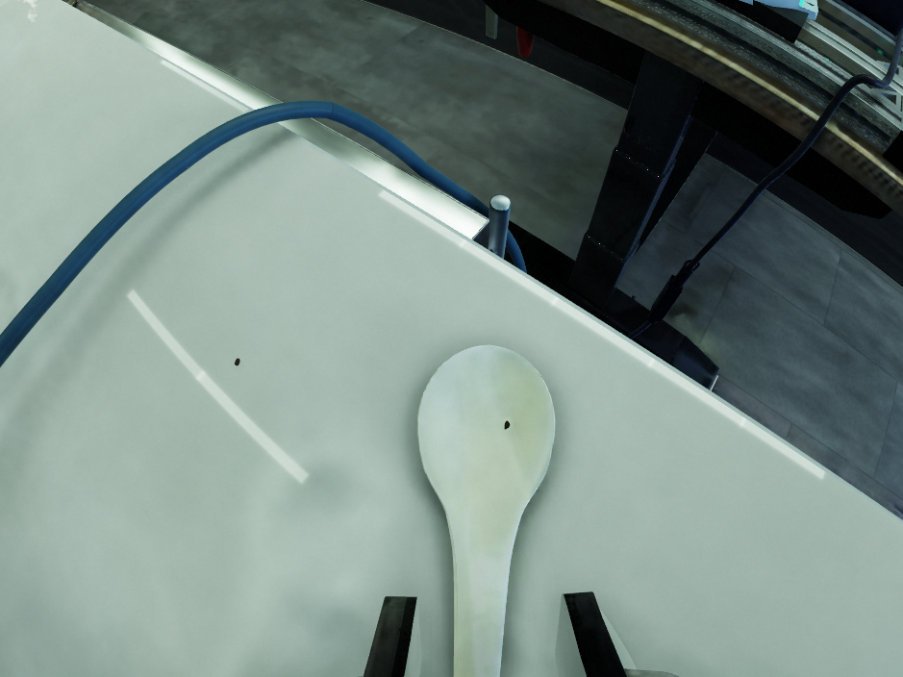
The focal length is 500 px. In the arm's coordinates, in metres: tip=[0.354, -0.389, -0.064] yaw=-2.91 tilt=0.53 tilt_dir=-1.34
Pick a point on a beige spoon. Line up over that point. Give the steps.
Beige spoon: pixel (481, 435)
Where the gripper would land: (484, 616)
Offset right in the picture ≈ 0.000 m
Offset up in the picture ≈ 0.051 m
Picture right, in the arm's axes = (cos(yaw), sin(yaw)) = (cos(-2.91), sin(-2.91)) = (-0.973, -0.230)
Picture up, in the arm's axes = (-sin(yaw), cos(yaw)) = (0.230, -0.973)
Move = offset right × picture right + offset up × picture up = 0.000 × (-0.973, -0.230) + 0.051 × (0.230, -0.973) = (0.012, -0.050) m
Goal = tip + move = (0.354, -0.389) + (0.012, -0.050) = (0.366, -0.439) m
Distance to move = √(0.012² + (-0.050)²) = 0.051 m
Lined up before the move (within 0.02 m)? 0.051 ≥ 0.02, so no
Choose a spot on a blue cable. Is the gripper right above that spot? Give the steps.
Blue cable: pixel (344, 117)
Where the gripper would land: (484, 616)
Offset right in the picture ≈ -0.059 m
Offset up in the picture ≈ 0.191 m
Picture right, in the arm's axes = (cos(yaw), sin(yaw)) = (cos(-2.91), sin(-2.91)) = (-0.973, -0.230)
Picture up, in the arm's axes = (-sin(yaw), cos(yaw)) = (0.230, -0.973)
Move = offset right × picture right + offset up × picture up = -0.059 × (-0.973, -0.230) + 0.191 × (0.230, -0.973) = (0.101, -0.172) m
Goal = tip + move = (0.354, -0.389) + (0.101, -0.172) = (0.455, -0.561) m
Distance to move = √(0.101² + (-0.172)²) = 0.199 m
Lined up (within 0.02 m)? 0.199 ≥ 0.02, so no
